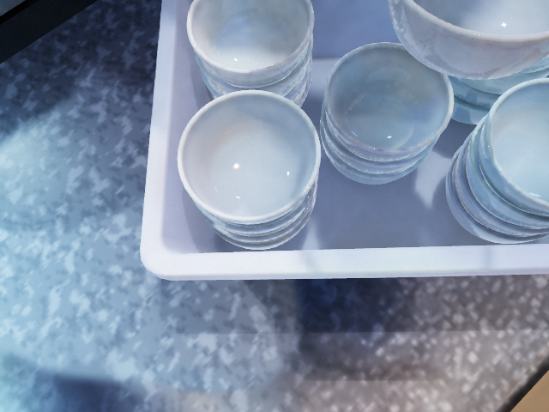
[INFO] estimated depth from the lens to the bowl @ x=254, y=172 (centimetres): 38.4
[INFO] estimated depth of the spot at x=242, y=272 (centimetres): 32.4
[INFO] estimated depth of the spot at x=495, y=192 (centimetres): 35.6
